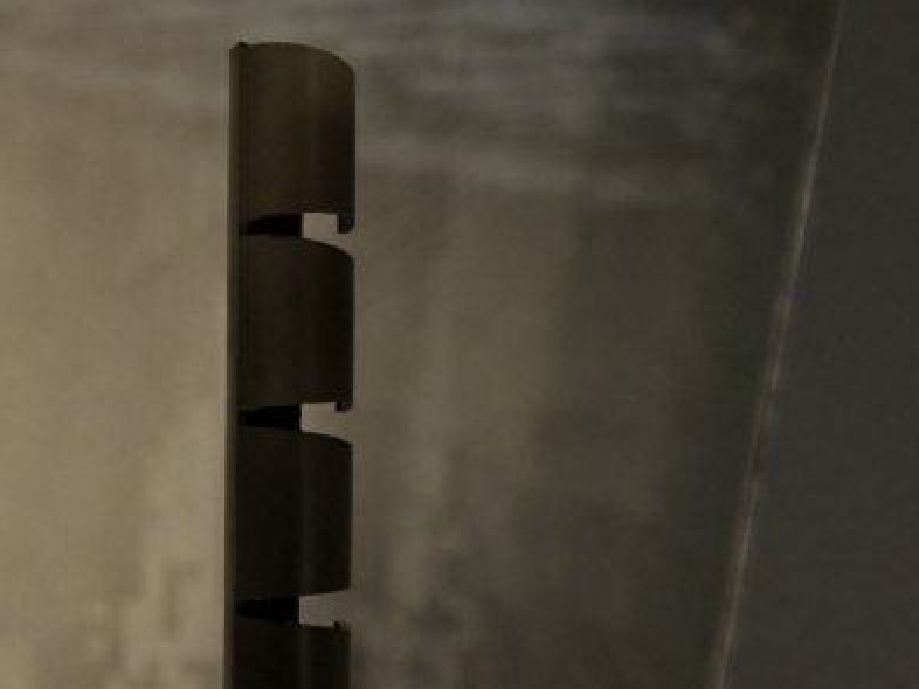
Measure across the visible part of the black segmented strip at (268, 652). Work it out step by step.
Real size ≈ 1.0 cm
Opposite edges: (222, 652), (350, 653)
Apparent size = √((350 − 222)² + (653 − 652)²) = 128 px
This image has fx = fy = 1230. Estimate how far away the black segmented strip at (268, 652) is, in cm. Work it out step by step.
Depth = focal length × real size ÷ apparent size = 1230 × 1.0 ÷ 128 = 9.6 cm
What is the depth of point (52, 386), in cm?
25.3
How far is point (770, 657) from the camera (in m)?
0.231
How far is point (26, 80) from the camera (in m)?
0.252
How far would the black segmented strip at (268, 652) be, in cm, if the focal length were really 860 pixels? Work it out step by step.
Depth = focal length × real size ÷ apparent size = 860 × 1.0 ÷ 128 = 6.7 cm
